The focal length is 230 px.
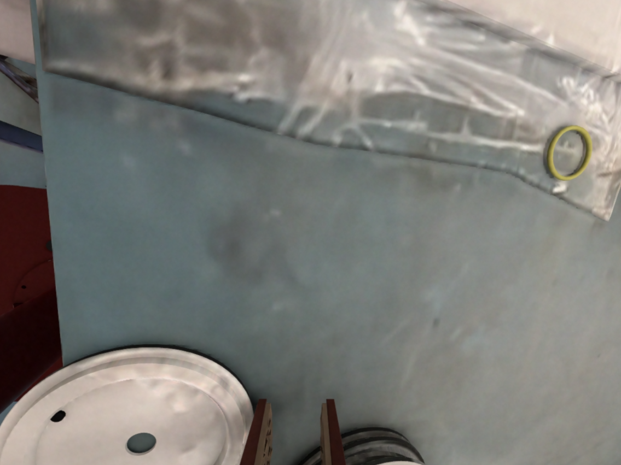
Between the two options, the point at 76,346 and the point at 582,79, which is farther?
the point at 582,79

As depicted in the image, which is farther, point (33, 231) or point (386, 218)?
point (33, 231)

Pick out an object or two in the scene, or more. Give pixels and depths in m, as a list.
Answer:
- yellow-green rubber band [552, 169]: 0.127 m

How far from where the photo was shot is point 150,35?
0.235 feet

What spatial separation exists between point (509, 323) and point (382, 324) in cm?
9.4

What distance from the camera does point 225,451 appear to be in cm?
10.6

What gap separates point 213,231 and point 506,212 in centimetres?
15.5

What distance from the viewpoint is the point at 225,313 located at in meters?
0.099

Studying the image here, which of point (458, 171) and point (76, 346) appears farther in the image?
point (458, 171)

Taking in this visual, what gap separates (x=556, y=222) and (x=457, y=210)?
0.079m

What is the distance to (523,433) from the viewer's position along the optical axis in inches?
7.09

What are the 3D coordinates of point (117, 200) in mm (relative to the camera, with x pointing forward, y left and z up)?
(80, 68, 11)

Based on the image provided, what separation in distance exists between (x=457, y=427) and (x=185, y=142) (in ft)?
0.756

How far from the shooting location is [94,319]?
0.086 meters

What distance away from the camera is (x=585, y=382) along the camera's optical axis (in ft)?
0.623

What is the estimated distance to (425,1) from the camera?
91mm

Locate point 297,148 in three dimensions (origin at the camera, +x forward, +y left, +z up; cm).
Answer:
(9.3, 0.5, 3.4)

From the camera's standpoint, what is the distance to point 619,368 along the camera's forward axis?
0.657 ft
